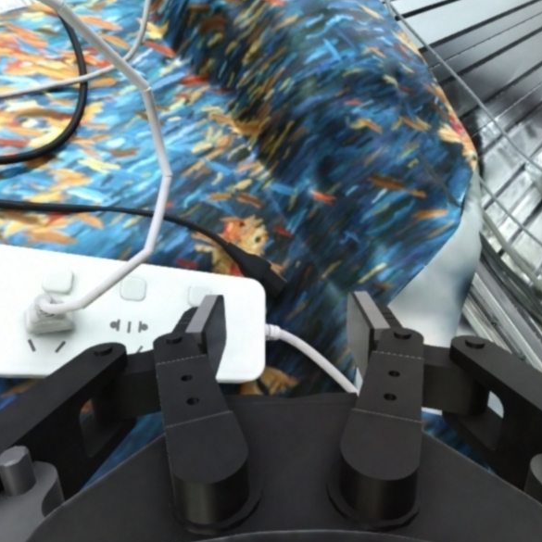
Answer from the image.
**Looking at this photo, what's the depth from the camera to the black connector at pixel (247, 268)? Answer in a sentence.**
The black connector at pixel (247, 268) sits about 30.3 cm away.

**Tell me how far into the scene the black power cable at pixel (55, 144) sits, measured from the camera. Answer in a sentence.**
I'd estimate 28.2 cm.

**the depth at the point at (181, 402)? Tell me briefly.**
About 7.7 cm from the camera.

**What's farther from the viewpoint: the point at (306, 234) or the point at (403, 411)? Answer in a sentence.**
The point at (306, 234) is deeper.

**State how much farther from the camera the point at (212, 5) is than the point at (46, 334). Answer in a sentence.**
It's 11.0 cm deeper.

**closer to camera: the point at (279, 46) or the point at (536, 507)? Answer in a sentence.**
Pretty sure it's the point at (536, 507).

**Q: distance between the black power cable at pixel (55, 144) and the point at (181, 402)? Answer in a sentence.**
It comes to 27.0 cm.

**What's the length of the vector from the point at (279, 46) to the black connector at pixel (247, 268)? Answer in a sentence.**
They're about 18.5 cm apart.

